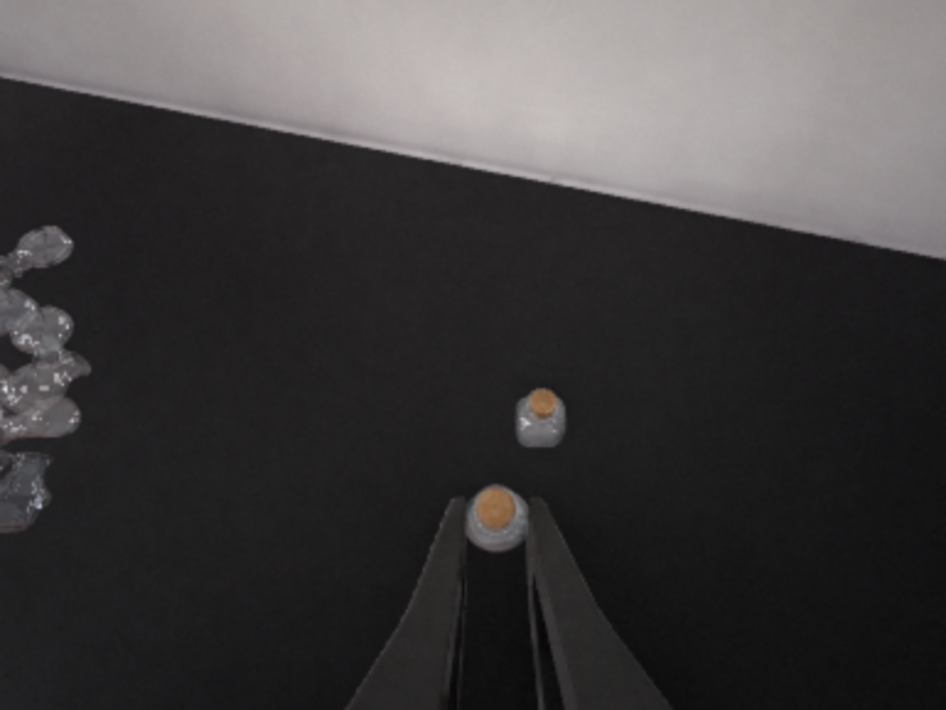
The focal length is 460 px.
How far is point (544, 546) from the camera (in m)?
0.089
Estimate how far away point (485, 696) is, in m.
0.124
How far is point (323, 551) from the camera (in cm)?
14.4
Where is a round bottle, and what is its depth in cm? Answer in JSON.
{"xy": [52, 377], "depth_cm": 16.8}
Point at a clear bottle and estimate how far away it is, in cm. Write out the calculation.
Location: (529, 433)
Edges: (516, 418), (564, 418)
Size in the image = 564 - 516 = 48 px
Physical size ≈ 1.5 cm
Depth = focal length × physical size / size in the image = 460 × 1.5 / 48 = 14.4 cm
